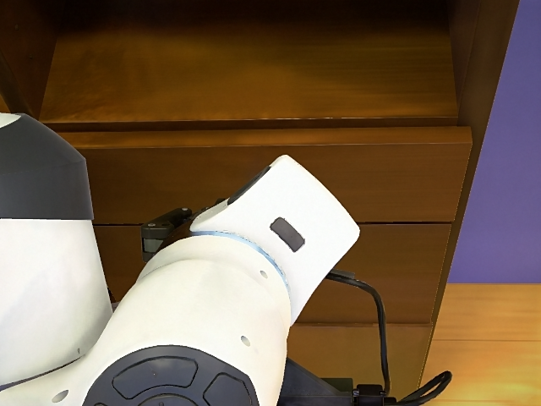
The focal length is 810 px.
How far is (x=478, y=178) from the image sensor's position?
138.4 cm

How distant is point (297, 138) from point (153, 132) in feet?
0.381

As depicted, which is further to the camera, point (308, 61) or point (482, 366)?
point (482, 366)

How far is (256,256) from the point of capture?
1.400ft

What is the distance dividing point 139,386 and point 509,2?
34.9cm

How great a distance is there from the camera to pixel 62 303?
1.188 feet

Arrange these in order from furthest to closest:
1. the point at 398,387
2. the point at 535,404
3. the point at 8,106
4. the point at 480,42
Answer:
the point at 535,404 → the point at 398,387 → the point at 8,106 → the point at 480,42

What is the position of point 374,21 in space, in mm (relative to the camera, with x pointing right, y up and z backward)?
(87, 151, -677)

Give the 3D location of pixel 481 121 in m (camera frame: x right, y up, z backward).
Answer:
(0.162, 0.063, -0.623)

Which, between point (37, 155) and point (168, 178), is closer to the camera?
point (37, 155)

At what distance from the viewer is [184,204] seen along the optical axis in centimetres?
71.4

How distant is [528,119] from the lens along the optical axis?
124.0 centimetres

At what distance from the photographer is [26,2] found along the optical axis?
0.625 m

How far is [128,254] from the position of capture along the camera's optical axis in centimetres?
80.0

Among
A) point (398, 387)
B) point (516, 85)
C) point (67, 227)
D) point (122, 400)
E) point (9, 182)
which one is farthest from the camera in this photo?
point (516, 85)

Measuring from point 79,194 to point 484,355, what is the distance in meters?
1.411

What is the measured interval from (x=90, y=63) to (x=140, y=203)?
0.128m

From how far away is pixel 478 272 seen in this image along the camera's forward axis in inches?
66.32

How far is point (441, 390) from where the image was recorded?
51.4 cm

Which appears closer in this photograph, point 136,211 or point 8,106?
point 8,106

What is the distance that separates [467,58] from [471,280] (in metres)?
1.208

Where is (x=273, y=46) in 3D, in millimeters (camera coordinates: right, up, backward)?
(2, 130, -671)

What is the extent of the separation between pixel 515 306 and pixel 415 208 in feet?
3.554
